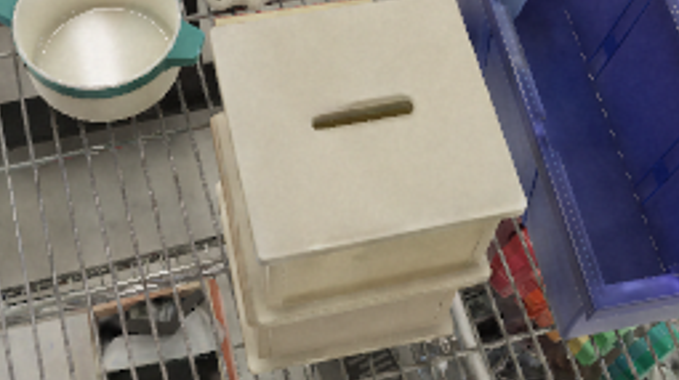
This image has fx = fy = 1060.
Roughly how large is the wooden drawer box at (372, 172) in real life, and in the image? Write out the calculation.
Actual span ≈ 18.2 cm
Edges: (338, 8), (399, 299)
Span in the image = √((399 − 338)² + (299 − 8)²) = 297 px
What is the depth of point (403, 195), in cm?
56.8
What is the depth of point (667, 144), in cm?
78.2
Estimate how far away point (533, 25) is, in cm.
90.0
